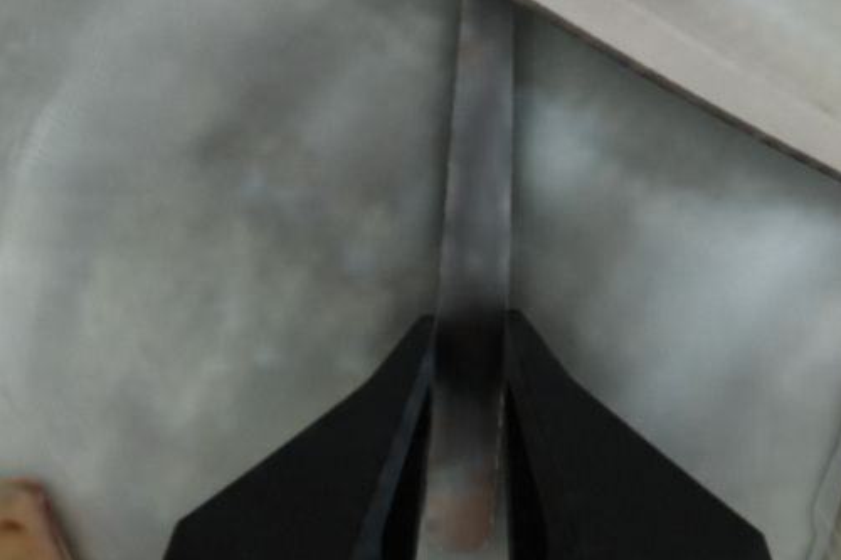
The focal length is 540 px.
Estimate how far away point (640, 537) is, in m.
0.04
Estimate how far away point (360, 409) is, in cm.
7.1
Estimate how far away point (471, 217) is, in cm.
11.4
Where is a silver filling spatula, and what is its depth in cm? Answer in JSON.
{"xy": [488, 180], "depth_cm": 11.3}
